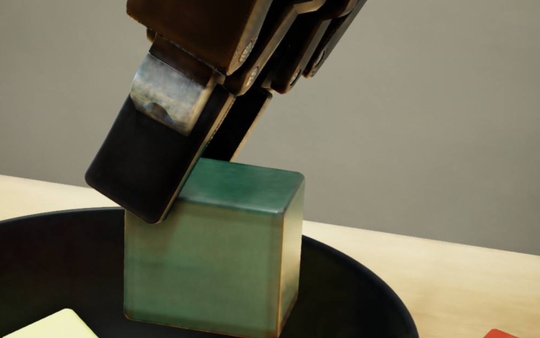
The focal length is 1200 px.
Tell me the distance between the camera and the surface at (x=471, y=161). [millimetres] Use a full sentence.
In this image, the depth of the surface at (x=471, y=161) is roughly 858 mm.
Along the viewing direction, how far away is the teal cube at pixel (x=207, y=278), in millimetres? Use a full sentence.
Seen from the camera, the teal cube at pixel (x=207, y=278) lies at a depth of 298 mm.
So how far is the surface at (x=58, y=53) from the teal cube at pixel (x=207, y=278), in millimetres? Use a full sentence.
The estimated distance from the teal cube at pixel (x=207, y=278) to the surface at (x=58, y=53) is 667 mm.
Find the distance between the surface at (x=441, y=226) and the camera. [millimetres] Use a full sentence.
The range from the camera to the surface at (x=441, y=226) is 881 mm.
Range to the surface at (x=337, y=78), in millimetres? Use a full sentence.
Relative to the camera, the surface at (x=337, y=78) sits at a depth of 871 mm.
Is the surface at (x=97, y=295) farther from the camera than the surface at (x=58, y=53), or is it the other way around? Use a full sentence.
Between the surface at (x=97, y=295) and the surface at (x=58, y=53), the object deeper in the scene is the surface at (x=58, y=53).
Tell me the distance from the viewpoint to the surface at (x=56, y=224). [millimetres] Use a full sentence.
The scene depth at the surface at (x=56, y=224) is 420 mm.
How much distance separates the camera from the surface at (x=179, y=239), in millimetres? Use a full sentence.
The surface at (x=179, y=239) appears at a camera distance of 296 mm.
